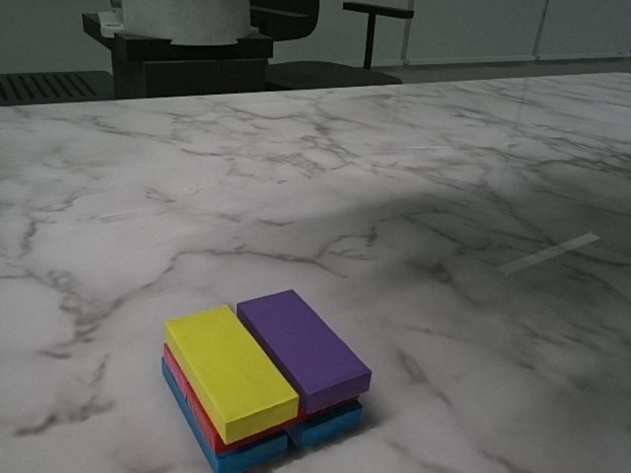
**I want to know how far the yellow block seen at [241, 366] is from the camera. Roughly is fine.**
Approximately 6 in.

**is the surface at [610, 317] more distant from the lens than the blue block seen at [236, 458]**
Yes.

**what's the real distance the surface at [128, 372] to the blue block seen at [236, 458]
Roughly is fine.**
Approximately 2 in.

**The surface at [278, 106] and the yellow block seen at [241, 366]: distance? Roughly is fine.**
Approximately 13 in.

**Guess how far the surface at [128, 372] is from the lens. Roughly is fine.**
Approximately 7 in.

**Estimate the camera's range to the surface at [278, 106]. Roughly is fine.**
Approximately 18 in.

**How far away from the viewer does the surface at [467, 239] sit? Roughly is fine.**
Approximately 10 in.

